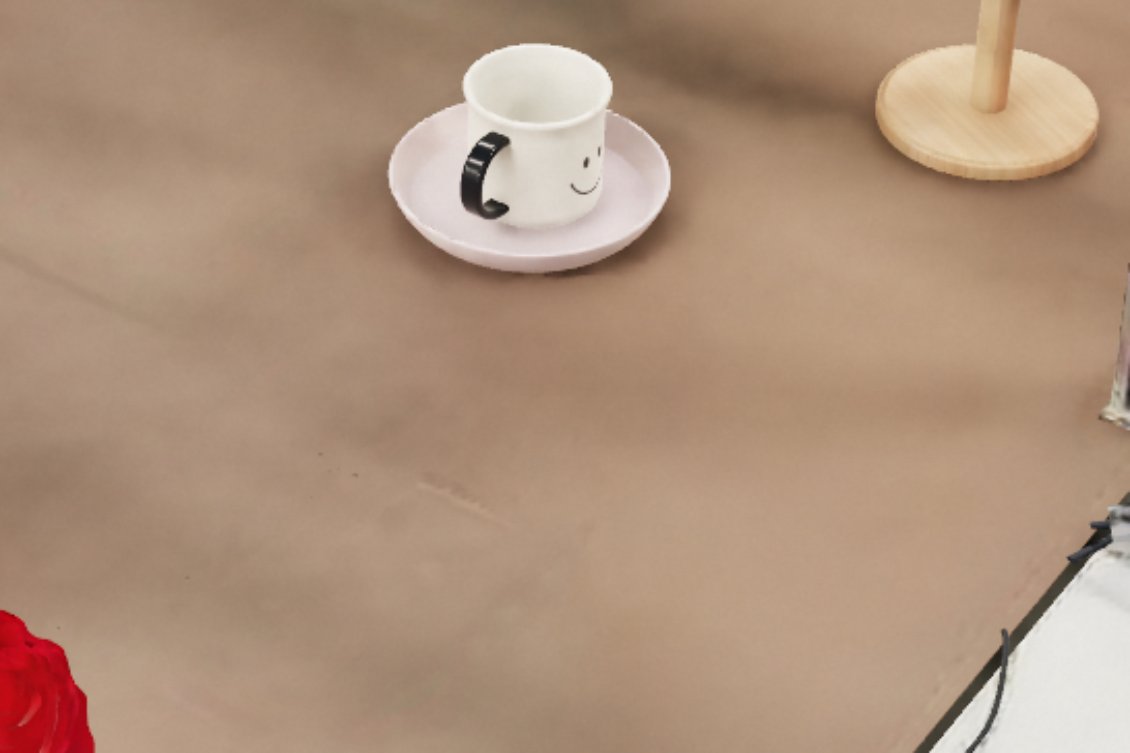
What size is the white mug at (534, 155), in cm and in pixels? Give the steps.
Actual span ~ 12.2 cm
Edges: (532, 227), (539, 43)
Span in pixels = sqrt((539 - 532)**2 + (227 - 43)**2) = 184 px
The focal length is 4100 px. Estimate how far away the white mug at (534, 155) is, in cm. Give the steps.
Depth = focal length * actual span / span in pixels = 4100 * 12.2 / 184 = 271.8 cm
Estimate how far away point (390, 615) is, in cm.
235.2
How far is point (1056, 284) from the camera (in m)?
2.617
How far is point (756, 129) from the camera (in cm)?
275.2
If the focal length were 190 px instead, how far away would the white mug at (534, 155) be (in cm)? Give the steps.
Depth = focal length * actual span / span in pixels = 190 * 12.2 / 184 = 12.6 cm
